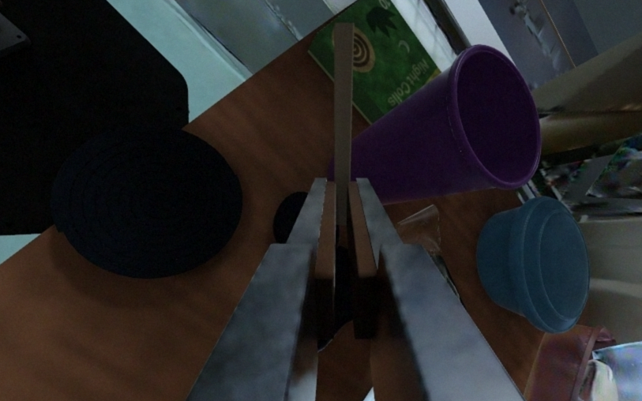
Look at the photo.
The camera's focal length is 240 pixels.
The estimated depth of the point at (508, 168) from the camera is 0.164 m.
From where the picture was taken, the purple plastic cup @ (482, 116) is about 0.187 m away.
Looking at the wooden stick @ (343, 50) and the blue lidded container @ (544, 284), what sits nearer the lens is the wooden stick.
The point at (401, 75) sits 0.309 m from the camera.
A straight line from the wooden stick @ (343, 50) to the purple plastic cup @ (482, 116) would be 0.177 m long.
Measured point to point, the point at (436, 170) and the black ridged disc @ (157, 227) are 0.205 m apart.
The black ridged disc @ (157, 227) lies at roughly 0.195 m from the camera.
